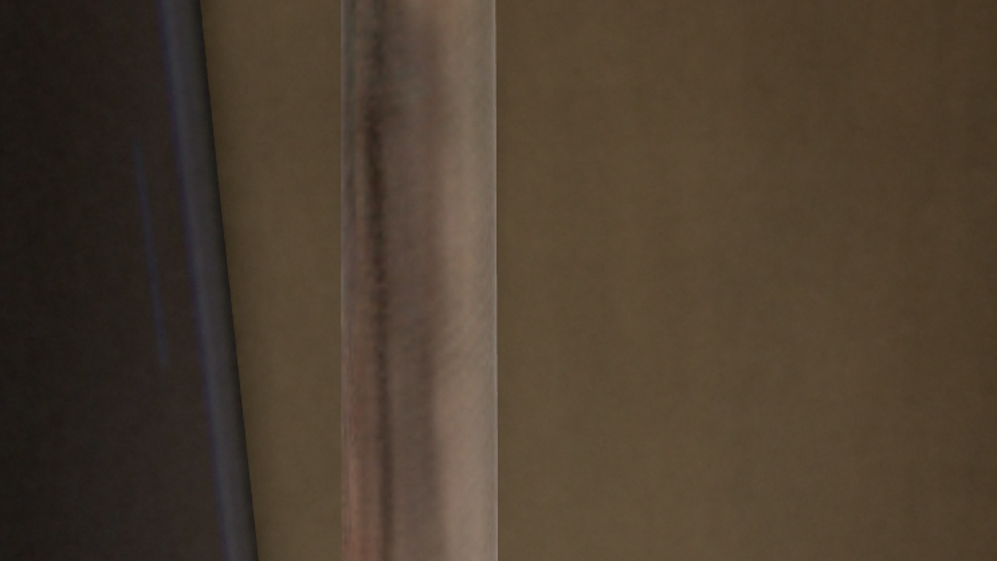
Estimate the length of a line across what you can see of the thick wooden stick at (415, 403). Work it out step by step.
True span ≈ 1.1 cm
Edges: (341, 404), (497, 403)
Apparent span = √((497 − 341)² + (404 − 403)²) = 156 px
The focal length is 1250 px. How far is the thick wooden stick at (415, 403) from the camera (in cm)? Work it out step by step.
Distance from the camera = focal length × true span / apparent span = 1250 × 1.1 / 156 = 8.8 cm
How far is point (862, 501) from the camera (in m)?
0.20
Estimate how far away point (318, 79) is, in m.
0.18
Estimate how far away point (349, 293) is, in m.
0.09
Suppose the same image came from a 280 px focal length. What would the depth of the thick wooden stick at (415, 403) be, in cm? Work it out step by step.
Distance from the camera = focal length × true span / apparent span = 280 × 1.1 / 156 = 2.0 cm
